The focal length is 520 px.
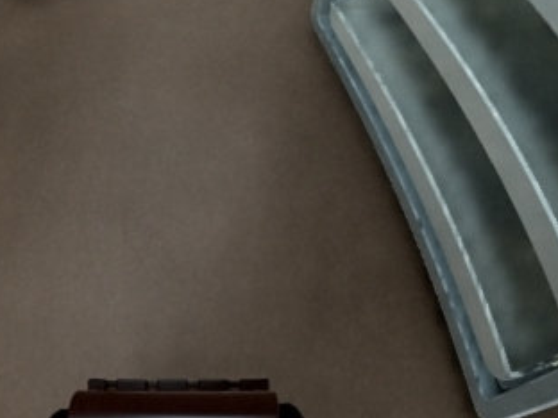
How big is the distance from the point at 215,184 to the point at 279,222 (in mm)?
42

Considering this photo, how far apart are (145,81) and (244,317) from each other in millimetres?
168

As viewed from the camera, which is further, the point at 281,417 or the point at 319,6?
the point at 319,6

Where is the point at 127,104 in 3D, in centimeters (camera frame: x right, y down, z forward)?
(-9.3, -6.7, 31.2)

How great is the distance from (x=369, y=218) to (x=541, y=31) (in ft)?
0.492

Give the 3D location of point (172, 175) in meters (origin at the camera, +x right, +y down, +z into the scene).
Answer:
(-0.060, -0.019, 0.288)

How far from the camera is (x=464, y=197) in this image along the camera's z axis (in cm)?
27.4

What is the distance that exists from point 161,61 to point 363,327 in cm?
21.3

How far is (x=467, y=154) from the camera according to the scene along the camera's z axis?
291 mm

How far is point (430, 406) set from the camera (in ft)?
0.791

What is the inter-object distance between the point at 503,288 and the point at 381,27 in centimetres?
19.2

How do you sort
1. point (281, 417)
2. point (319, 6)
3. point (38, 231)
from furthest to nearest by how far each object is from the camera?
point (319, 6) > point (38, 231) > point (281, 417)

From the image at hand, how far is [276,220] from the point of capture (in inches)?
11.09

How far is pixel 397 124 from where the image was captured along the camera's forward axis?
281 millimetres

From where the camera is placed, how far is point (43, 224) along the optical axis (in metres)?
0.264

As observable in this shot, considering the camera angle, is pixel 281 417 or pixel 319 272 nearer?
pixel 281 417

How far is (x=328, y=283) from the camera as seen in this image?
267 millimetres

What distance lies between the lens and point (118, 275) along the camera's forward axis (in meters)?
0.255

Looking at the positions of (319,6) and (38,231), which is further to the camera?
(319,6)

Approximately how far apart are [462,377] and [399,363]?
3.6cm

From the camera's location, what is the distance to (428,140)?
292 millimetres

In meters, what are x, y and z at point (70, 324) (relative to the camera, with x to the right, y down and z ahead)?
(-0.103, 0.057, 0.239)

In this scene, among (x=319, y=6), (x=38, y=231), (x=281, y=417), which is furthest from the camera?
(x=319, y=6)
